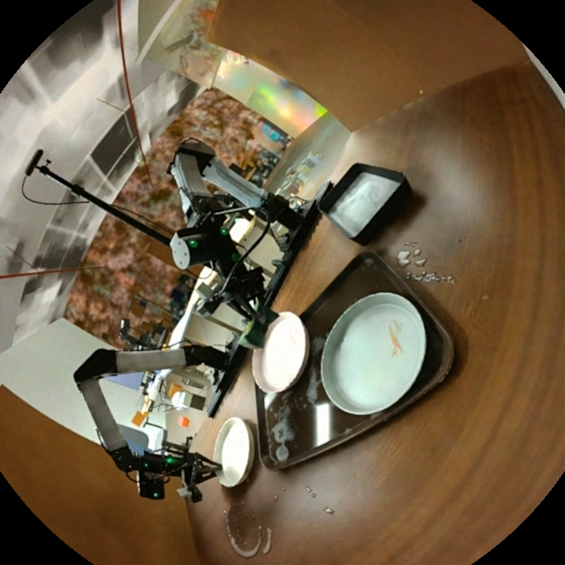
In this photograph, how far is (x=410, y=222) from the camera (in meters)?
0.38

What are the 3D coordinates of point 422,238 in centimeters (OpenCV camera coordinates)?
(23.8, -7.4, 34.5)

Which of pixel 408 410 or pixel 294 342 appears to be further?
pixel 294 342

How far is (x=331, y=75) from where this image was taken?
2.024 feet

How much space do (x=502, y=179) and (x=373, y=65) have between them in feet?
2.03

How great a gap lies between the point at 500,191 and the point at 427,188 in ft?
0.52

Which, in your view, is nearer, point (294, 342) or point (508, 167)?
point (508, 167)

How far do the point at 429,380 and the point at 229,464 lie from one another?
517 millimetres

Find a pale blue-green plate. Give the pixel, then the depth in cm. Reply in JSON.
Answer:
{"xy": [375, 351], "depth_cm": 32.1}

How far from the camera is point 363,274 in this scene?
431 mm

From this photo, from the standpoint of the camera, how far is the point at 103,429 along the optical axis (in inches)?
14.08

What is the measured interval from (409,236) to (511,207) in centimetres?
19.6

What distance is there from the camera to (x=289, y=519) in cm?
25.1

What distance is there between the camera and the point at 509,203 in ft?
0.69

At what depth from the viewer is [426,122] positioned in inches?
17.66

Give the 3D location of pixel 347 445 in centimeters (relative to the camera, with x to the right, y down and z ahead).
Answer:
(9.5, 23.7, 27.5)

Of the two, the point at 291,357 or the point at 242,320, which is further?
the point at 242,320

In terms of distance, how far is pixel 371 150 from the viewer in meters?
0.64
